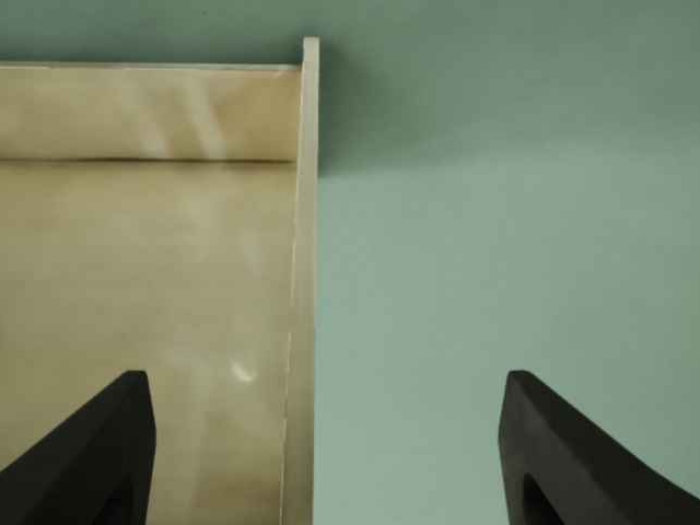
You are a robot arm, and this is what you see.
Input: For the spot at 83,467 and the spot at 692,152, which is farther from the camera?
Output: the spot at 692,152
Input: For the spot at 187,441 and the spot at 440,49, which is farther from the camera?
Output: the spot at 440,49
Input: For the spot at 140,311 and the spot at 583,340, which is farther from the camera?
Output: the spot at 583,340
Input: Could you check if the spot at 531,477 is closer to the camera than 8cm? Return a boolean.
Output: false
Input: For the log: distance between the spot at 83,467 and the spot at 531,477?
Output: 5.8cm
